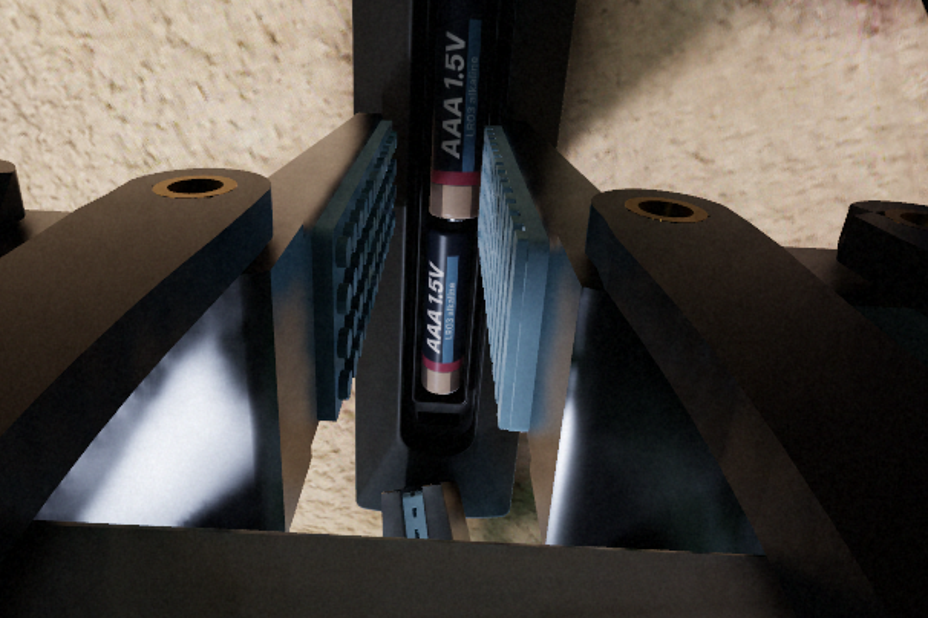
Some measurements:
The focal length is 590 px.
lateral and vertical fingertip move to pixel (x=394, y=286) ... left by 0 in, then down by 1 in
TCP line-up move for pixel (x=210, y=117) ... left by 2 in, then up by 0 in
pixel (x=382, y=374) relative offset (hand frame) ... left by 1 in, then down by 2 in, then forward by 1 in
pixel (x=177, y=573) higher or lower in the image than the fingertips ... lower
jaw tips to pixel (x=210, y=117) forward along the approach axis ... 1 in
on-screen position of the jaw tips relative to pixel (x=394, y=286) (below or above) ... above
